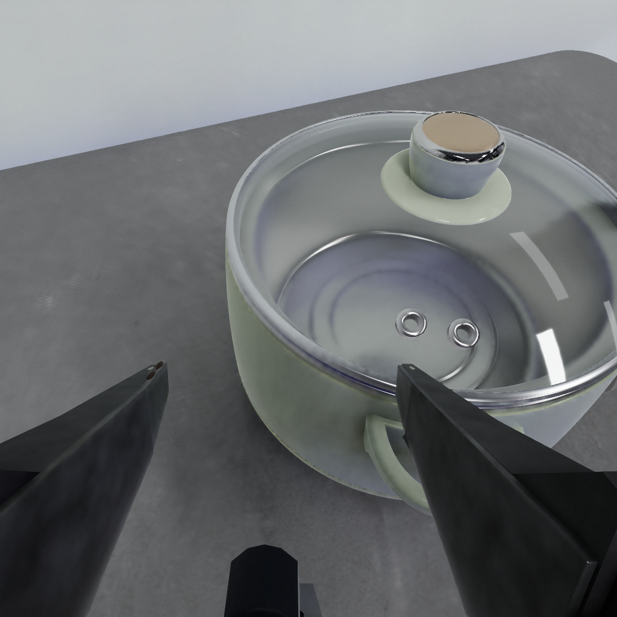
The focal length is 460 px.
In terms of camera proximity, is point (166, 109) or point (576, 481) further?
point (166, 109)

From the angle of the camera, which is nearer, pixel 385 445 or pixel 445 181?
pixel 385 445

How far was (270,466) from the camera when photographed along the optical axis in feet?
1.044

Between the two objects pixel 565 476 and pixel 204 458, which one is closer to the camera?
pixel 565 476

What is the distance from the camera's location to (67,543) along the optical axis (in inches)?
3.41

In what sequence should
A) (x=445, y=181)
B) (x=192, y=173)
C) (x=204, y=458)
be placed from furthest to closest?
1. (x=192, y=173)
2. (x=204, y=458)
3. (x=445, y=181)

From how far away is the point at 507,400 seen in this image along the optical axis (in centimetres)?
19.2

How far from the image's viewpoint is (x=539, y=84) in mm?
689

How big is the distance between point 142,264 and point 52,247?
3.67 inches

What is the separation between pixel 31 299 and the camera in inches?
15.97

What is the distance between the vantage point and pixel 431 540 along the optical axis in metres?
0.291

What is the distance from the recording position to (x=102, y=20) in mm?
468

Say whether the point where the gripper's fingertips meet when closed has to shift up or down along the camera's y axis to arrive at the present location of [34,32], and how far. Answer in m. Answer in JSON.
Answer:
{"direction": "up", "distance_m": 0.291}

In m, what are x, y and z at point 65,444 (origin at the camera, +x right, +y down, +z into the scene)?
(-0.046, 0.026, 0.089)

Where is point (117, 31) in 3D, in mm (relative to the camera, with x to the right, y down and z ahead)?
(-198, -287, 481)

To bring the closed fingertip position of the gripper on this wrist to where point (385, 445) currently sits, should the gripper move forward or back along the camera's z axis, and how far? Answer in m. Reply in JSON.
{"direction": "forward", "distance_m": 0.062}

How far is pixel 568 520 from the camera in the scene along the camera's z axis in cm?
6.9

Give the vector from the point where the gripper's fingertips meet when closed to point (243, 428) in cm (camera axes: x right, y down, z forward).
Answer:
(-4.0, 6.5, 19.7)

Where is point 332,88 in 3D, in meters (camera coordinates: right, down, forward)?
(0.033, -0.303, 0.638)

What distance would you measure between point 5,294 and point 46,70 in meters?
0.243

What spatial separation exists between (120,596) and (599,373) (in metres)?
0.281

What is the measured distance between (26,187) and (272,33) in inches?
13.02

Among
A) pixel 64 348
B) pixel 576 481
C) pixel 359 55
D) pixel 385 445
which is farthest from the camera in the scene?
pixel 359 55

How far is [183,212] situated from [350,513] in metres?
0.337

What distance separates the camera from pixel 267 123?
60.1 cm

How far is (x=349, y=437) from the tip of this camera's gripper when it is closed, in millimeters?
106

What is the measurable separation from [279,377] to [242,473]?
0.114 metres
